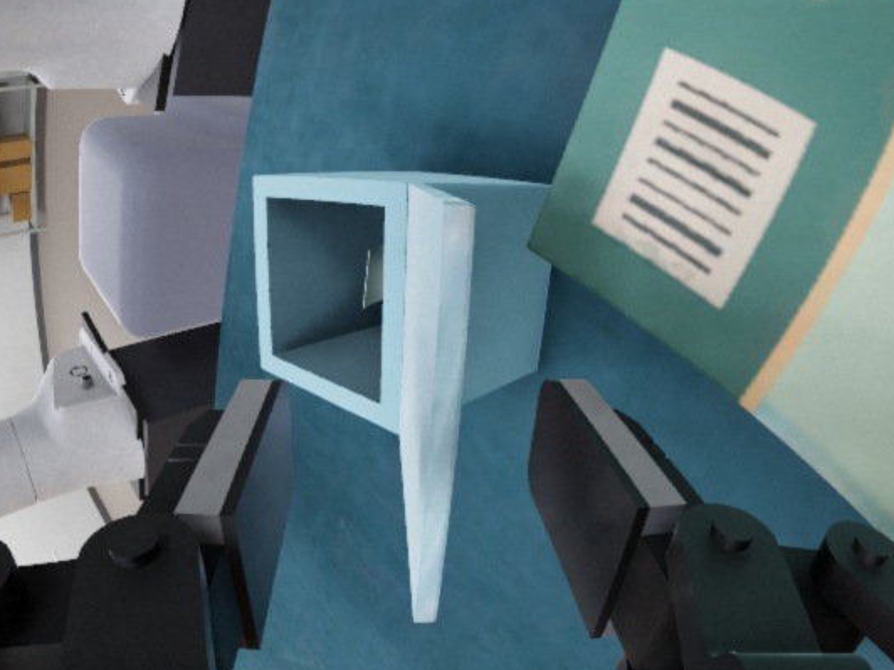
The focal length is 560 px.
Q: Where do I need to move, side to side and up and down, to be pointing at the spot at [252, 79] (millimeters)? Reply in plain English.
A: 101 millimeters to the left and 104 millimeters up to line up with the spot at [252, 79].
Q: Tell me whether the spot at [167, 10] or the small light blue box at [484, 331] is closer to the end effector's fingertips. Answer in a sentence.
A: Go with the small light blue box at [484, 331].
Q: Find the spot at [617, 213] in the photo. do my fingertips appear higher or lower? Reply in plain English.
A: The fingertips are lower in the photo.
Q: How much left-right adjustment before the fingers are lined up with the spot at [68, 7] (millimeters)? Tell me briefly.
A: From here, 209 millimeters to the left.
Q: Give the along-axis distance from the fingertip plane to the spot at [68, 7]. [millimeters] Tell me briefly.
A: About 281 millimeters along the axis.
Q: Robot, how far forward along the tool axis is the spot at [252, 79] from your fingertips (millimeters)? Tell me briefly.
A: Around 393 millimeters to go.
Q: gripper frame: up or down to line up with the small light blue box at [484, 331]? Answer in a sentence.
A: To aim directly at the small light blue box at [484, 331], the end effector must shift, in its own frame, down.
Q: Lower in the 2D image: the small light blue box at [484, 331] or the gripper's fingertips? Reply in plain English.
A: The gripper's fingertips are lower in the 2D image.
